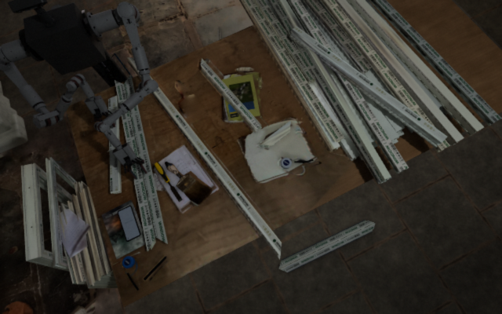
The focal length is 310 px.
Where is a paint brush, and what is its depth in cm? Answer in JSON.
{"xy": [201, 191], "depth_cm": 166.0}
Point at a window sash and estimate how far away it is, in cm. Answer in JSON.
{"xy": [85, 207], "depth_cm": 172.5}
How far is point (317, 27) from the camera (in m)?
1.868
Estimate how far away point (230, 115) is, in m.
1.833
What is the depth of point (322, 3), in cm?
195.2
